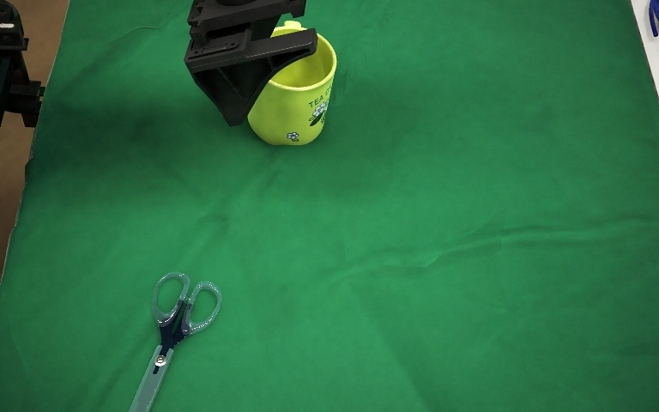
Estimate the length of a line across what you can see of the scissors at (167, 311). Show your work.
Real size ≈ 5.2 cm
Edges: (152, 294), (190, 335)
Size in the image = sqrt((190 - 152)^2 + (335 - 294)^2) = 56 px
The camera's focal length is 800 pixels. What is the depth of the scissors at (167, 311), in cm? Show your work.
Depth = focal length * real size / size in the image = 800 * 5.2 / 56 = 74.3 cm
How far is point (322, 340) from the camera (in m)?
0.737
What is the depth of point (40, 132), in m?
0.820
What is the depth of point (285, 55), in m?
0.609
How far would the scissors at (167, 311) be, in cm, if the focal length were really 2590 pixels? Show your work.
Depth = focal length * real size / size in the image = 2590 * 5.2 / 56 = 240.5 cm
